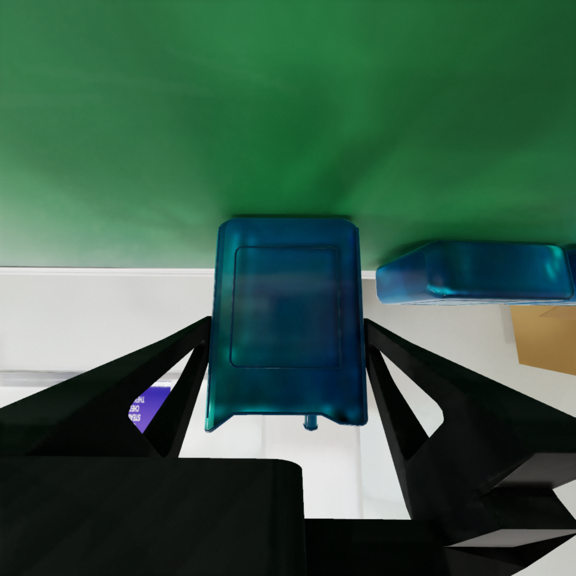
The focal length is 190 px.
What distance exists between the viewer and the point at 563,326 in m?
0.825

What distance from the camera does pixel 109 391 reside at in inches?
1.99

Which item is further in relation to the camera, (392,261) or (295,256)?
(392,261)

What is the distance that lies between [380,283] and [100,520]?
23.6 centimetres

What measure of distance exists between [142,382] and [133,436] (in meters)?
0.016

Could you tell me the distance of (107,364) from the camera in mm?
61

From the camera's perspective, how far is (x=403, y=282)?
0.178 metres

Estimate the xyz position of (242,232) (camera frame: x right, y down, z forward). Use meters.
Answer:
(-0.027, -0.034, 0.113)

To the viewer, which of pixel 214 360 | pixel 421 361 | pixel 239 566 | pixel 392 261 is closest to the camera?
pixel 239 566

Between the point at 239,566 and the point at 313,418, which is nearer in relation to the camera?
the point at 239,566

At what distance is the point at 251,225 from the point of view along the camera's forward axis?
0.114 m

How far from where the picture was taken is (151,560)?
0.027 metres

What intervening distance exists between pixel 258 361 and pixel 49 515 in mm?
75

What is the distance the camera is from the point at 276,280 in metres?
0.108

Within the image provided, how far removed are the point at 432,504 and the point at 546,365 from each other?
1.450 metres

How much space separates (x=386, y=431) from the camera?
87 mm

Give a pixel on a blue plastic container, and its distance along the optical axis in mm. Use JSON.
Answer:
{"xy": [532, 277], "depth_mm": 150}

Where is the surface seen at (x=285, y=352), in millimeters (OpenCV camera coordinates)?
(-1, 36, 103)
